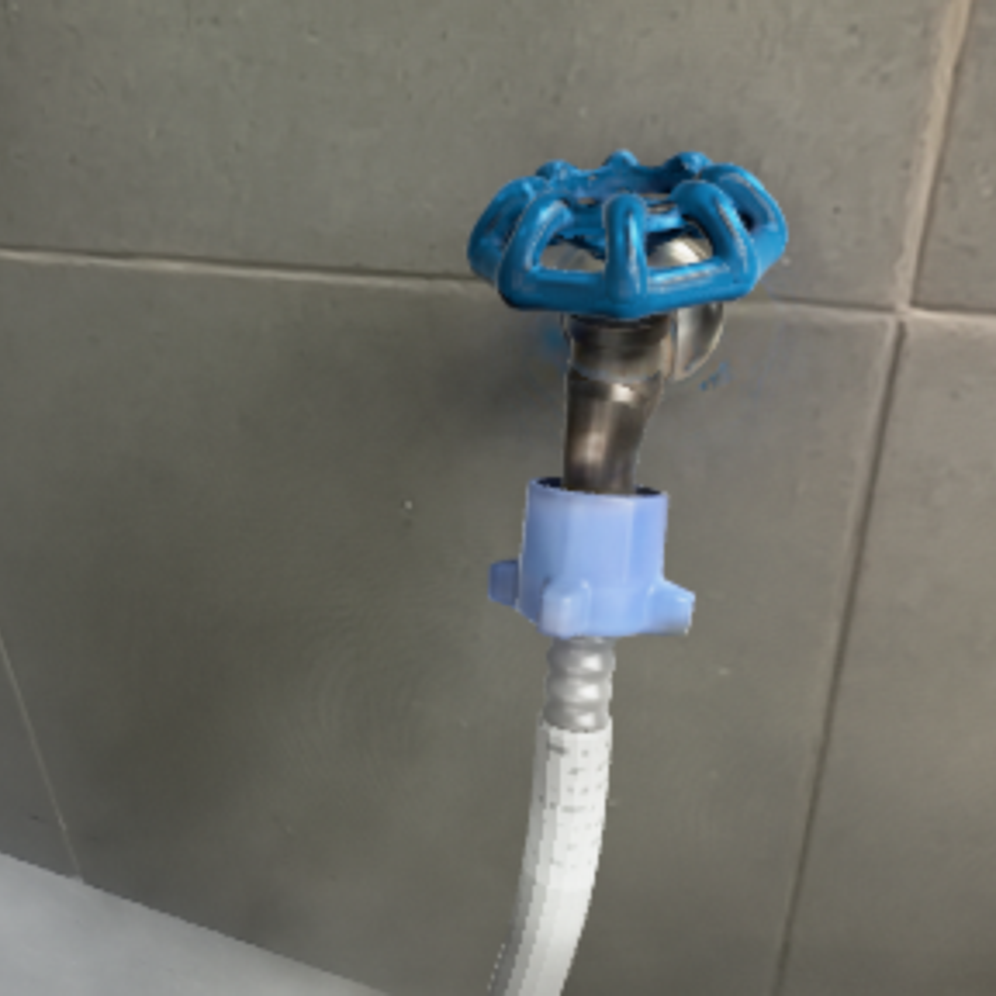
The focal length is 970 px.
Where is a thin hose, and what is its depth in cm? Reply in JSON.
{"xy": [558, 783], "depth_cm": 21.4}
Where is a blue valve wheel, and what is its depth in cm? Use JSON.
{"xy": [551, 216], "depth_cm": 17.3}
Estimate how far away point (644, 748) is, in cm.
32.2
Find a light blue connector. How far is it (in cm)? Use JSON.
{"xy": [596, 544], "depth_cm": 19.7}
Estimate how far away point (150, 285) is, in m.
0.311
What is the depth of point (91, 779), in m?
0.468
